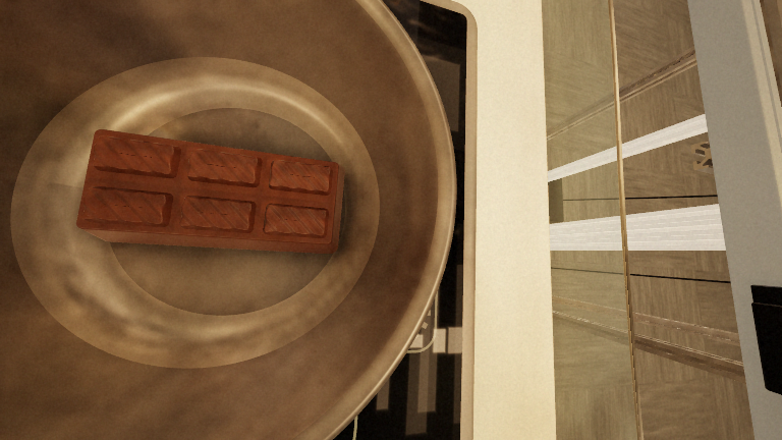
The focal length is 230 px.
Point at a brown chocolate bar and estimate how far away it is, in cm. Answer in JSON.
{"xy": [146, 179], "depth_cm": 6.5}
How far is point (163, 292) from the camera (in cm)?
7.4
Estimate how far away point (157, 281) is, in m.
0.07
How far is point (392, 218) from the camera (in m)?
0.08
